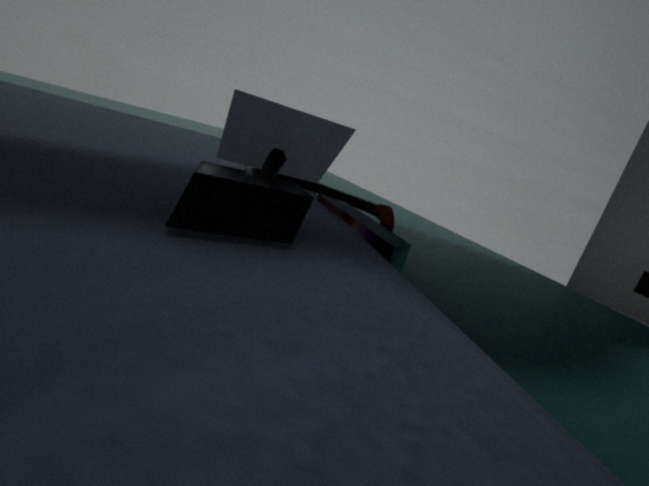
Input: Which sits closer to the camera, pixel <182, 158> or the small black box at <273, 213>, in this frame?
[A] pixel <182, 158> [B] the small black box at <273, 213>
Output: B
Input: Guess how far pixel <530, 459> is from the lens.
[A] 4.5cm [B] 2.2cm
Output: A
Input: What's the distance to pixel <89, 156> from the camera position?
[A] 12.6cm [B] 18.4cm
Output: A
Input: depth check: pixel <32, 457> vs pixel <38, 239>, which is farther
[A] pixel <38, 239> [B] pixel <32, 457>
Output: A
